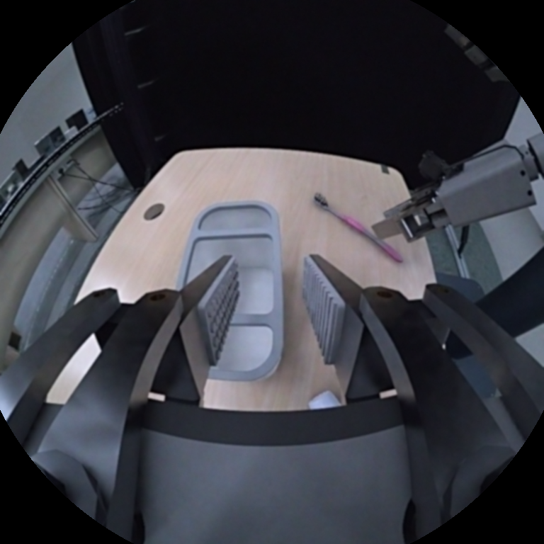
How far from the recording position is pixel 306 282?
0.315ft

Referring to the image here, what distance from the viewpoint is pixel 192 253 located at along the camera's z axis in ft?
0.541

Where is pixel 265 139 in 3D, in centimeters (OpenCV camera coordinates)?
(-4.6, -90.5, 124.5)

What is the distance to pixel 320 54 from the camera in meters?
0.707

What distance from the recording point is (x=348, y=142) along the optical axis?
1.167 meters

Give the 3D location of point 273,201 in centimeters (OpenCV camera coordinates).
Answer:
(0.2, -12.3, 35.3)

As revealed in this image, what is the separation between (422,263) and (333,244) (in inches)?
6.16

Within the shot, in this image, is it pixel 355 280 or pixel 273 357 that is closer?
pixel 273 357

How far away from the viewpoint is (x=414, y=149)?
1.058 meters

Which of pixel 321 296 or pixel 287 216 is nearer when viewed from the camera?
pixel 321 296

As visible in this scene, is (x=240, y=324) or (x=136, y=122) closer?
(x=240, y=324)

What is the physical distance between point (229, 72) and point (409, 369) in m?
1.541

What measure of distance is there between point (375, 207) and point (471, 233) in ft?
5.096

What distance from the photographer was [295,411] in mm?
22

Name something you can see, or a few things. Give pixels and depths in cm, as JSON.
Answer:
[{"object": "pink toothbrush", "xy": [321, 203], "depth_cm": 33.3}]

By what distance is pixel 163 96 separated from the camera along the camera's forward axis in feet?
3.093

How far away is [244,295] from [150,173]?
4.020 ft

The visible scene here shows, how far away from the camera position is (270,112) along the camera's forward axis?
110.3 cm
